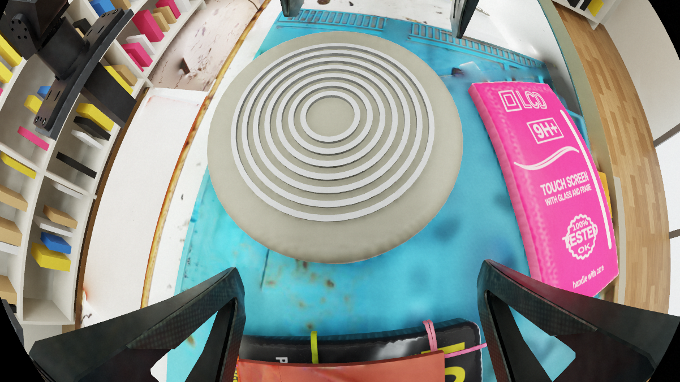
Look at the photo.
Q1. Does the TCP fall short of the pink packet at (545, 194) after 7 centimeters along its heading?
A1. No

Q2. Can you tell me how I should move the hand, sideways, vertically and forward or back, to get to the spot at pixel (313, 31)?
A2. 3.6 centimeters to the left, 11.3 centimeters up, 17.0 centimeters forward

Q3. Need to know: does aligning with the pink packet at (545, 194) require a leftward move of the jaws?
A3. No

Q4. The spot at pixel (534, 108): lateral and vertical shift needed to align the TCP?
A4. 13.6 centimeters to the right, 5.6 centimeters up

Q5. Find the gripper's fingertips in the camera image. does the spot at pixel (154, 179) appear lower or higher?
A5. Higher

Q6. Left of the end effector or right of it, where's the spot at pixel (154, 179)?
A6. Left

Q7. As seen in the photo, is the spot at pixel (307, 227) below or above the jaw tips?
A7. Above

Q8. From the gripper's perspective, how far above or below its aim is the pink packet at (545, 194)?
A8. 0.6 centimeters up

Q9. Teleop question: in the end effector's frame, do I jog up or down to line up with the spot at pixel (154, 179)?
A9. Down

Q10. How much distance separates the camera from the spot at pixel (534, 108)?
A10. 17.1 centimeters

